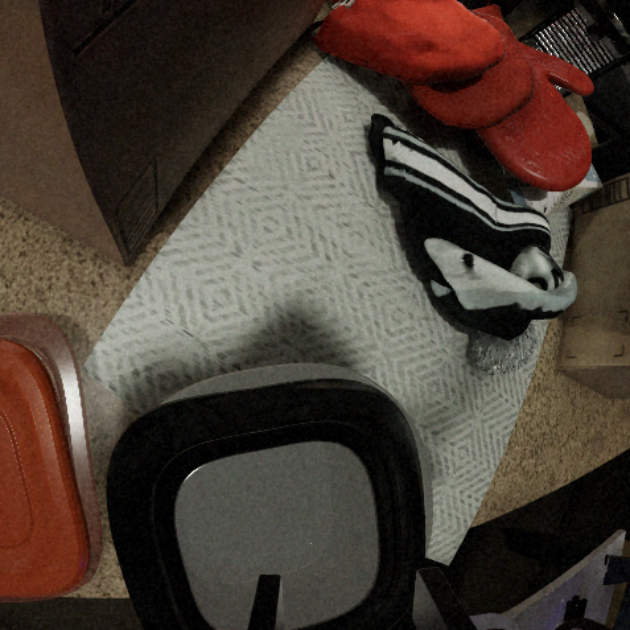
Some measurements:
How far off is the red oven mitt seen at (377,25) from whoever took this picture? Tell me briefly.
11.3 inches, roughly.
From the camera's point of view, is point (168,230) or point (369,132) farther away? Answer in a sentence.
Point (369,132) lies farther out.
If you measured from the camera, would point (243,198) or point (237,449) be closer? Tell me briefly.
Closer: point (237,449)
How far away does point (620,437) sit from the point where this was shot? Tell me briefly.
Estimated at 17.9 inches.
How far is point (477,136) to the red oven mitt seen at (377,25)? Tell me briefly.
6.1 inches
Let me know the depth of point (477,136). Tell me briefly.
Roughly 14.3 inches.
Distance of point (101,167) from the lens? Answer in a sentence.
I'd say 4.8 inches.
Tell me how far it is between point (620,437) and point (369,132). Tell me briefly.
Close to 22.0 inches.
